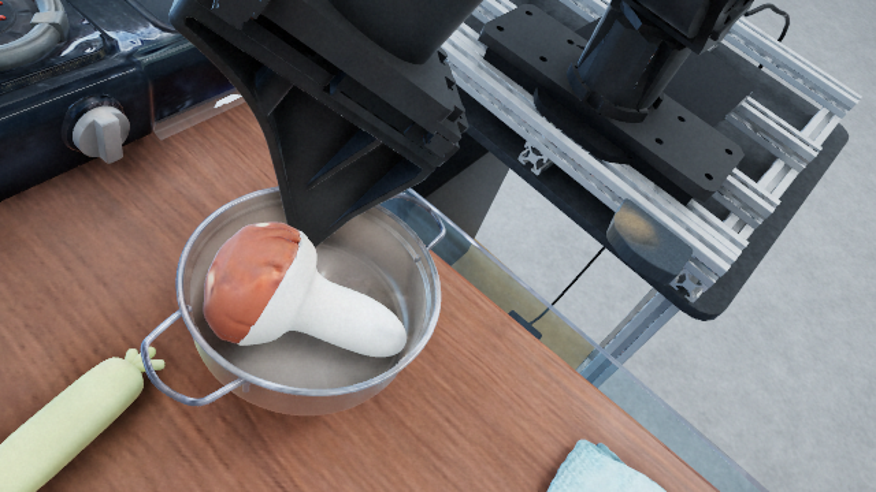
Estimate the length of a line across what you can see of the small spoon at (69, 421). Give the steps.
Physical size ≈ 2.1 cm
Edges: (51, 400), (88, 443)
Apparent size = √((88 - 51)² + (443 - 400)²) = 57 px
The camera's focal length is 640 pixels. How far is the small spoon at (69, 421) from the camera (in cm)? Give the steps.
Distance = focal length · physical size / apparent size = 640 · 2.1 / 57 = 23.6 cm
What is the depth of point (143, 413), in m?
0.263
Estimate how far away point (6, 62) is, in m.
0.289
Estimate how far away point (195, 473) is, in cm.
25.5
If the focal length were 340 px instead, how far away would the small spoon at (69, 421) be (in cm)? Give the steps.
Distance = focal length · physical size / apparent size = 340 · 2.1 / 57 = 12.5 cm
